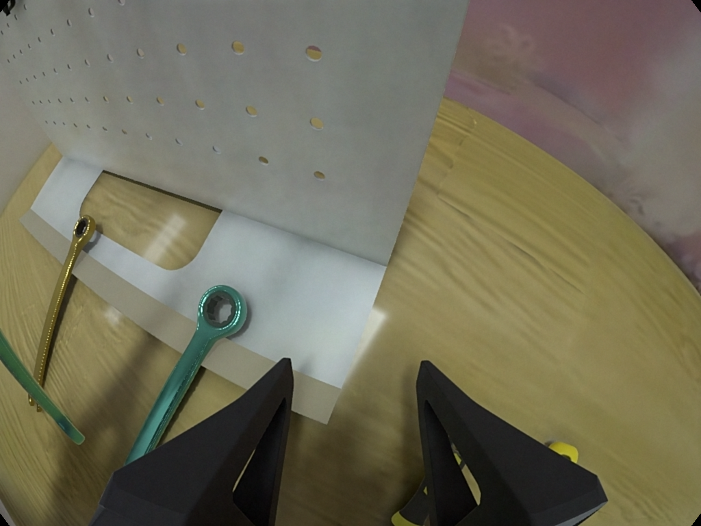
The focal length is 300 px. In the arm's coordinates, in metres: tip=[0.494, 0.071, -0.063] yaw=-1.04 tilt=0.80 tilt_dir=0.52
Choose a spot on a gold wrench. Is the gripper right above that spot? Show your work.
Gold wrench: pixel (78, 238)
Going straight down, the gripper lands at: (353, 372)
Offset right in the picture: about -0.198 m
Offset up in the picture: about 0.065 m
Picture right, in the arm's axes = (cos(yaw), sin(yaw)) = (cos(-1.04), sin(-1.04)) = (0.506, -0.862)
Picture up, in the arm's axes = (-sin(yaw), cos(yaw)) = (0.862, 0.506)
Move = offset right * picture right + offset up * picture up = -0.198 * (0.506, -0.862) + 0.065 * (0.862, 0.506) = (-0.044, 0.204) m
New position = tip + move = (0.494, 0.071) + (-0.044, 0.204) = (0.450, 0.275) m
Length of the move = sqrt((-0.044)^2 + 0.204^2) = 0.209 m
Lined up (within 0.02 m)? 0.209 >= 0.02, so no
